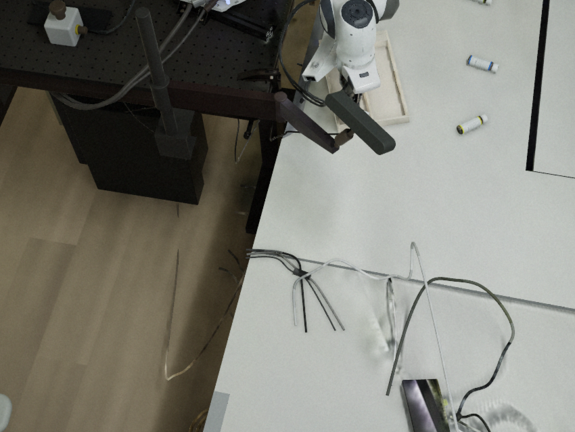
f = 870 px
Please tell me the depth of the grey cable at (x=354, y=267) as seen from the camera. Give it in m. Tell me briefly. The estimated depth of the grey cable at (x=354, y=267) from the camera is 1.94m.
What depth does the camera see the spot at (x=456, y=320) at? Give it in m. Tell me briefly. Looking through the camera, the spot at (x=456, y=320) is about 1.91m away.
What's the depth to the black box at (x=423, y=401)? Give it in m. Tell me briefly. The distance between the lens and the black box at (x=423, y=401) is 1.80m.
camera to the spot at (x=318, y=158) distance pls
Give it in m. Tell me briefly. In this image, the depth of the spot at (x=318, y=158) is roughly 2.13m.
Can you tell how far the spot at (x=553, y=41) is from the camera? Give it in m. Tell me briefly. The camera sees the spot at (x=553, y=41) at a depth of 2.29m.
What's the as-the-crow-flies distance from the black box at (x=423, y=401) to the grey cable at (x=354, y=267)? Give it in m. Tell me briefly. From the black box at (x=423, y=401) to the grey cable at (x=354, y=267) it is 0.33m.
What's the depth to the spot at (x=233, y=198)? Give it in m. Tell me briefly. The depth of the spot at (x=233, y=198) is 2.92m.
